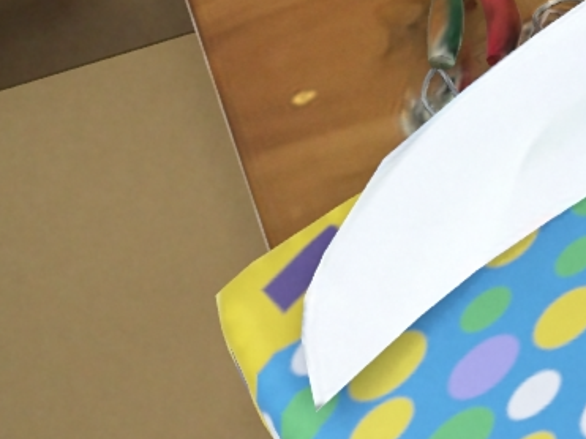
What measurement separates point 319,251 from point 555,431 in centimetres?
10.5

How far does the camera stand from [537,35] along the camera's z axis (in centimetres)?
75.2

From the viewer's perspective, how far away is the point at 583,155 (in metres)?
0.712

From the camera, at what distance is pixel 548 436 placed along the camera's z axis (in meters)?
0.662

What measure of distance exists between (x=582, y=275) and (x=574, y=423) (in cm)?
5.5

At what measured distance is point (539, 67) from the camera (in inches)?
29.07

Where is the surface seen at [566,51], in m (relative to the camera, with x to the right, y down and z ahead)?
(0.098, -0.061, 0.741)

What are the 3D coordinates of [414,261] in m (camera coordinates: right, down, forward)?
(0.041, 0.014, 0.694)

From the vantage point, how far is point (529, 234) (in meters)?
0.702

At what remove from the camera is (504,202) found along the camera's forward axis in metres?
0.705

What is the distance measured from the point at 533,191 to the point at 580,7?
9.0cm

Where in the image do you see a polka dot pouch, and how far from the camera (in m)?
[533,294], 0.689 m

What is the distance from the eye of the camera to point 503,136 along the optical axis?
2.359 ft

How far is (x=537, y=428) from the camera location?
0.664 meters

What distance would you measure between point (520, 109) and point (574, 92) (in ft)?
0.066
